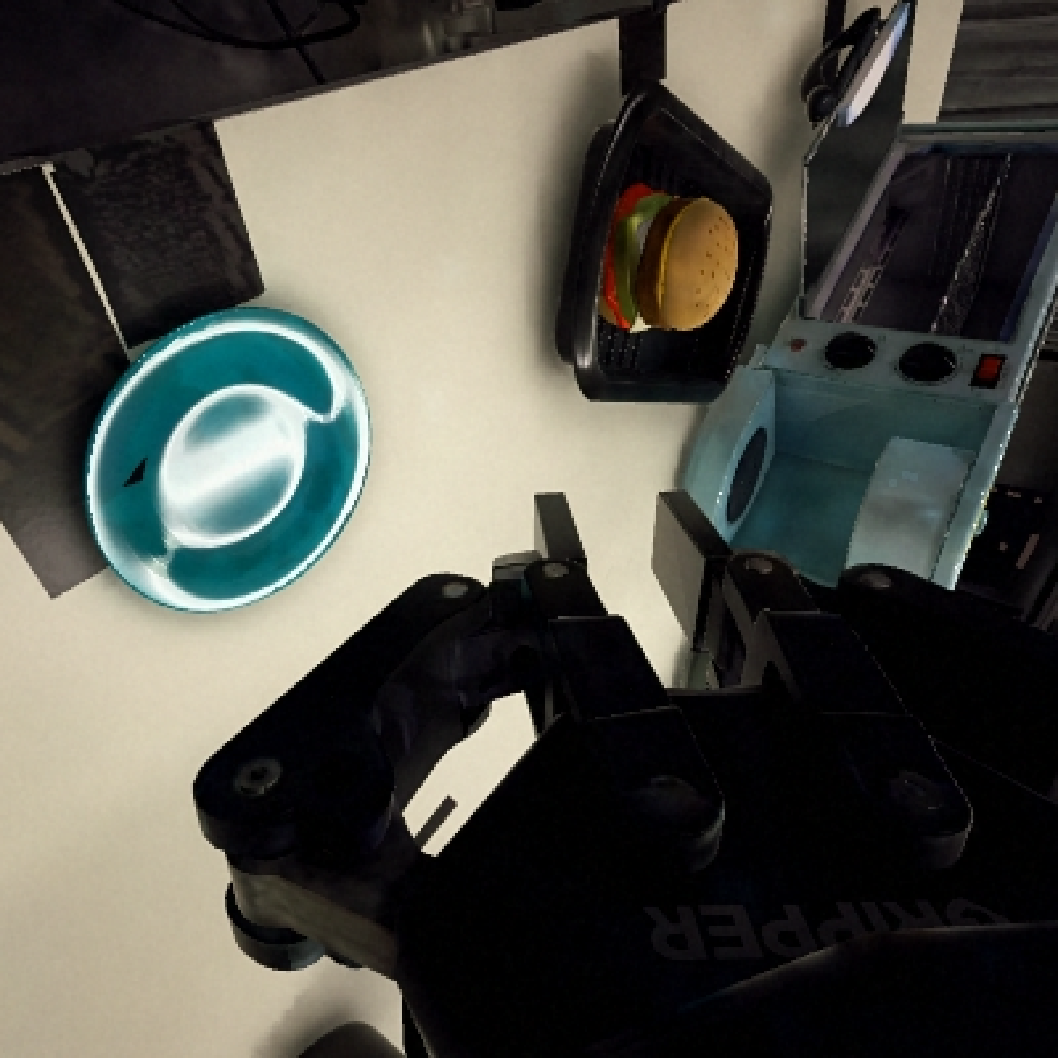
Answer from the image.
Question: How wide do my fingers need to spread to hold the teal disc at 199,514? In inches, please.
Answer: Somewhere near 4.1 in.

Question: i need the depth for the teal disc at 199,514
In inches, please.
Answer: Depth: 9.3 in.

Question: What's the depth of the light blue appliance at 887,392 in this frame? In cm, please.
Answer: The camera is 53.1 cm from the light blue appliance at 887,392.

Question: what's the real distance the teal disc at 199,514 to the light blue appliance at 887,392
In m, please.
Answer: Straight line: 0.508 m.

